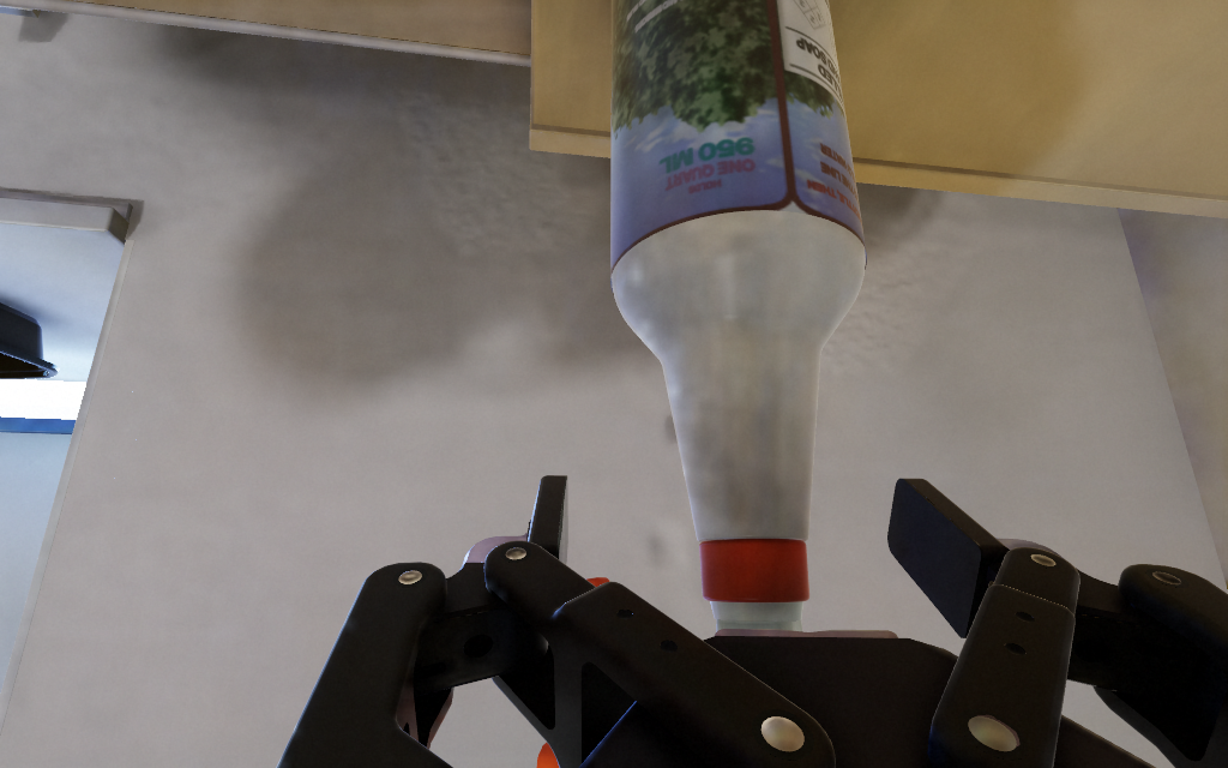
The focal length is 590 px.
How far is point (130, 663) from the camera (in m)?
0.312
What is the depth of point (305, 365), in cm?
37.2
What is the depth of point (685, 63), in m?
0.187
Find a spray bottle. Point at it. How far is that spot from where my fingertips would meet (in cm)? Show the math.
Where the fingertips would meet: at (720, 486), depth ≈ 17.1 cm
Spray bottle: at (744, 330), depth ≈ 17.3 cm
Ahead = object depth − fingertip depth = 17.3 − 17.1 = 0.2 cm
Right of the fingertips ≈ 0.7 cm
Down from the fingertips ≈ -4.5 cm
Total distance = √(ahead² + right² + down²) = √(0.2² + 0.7² + (-4.5)²) = 4.6 cm
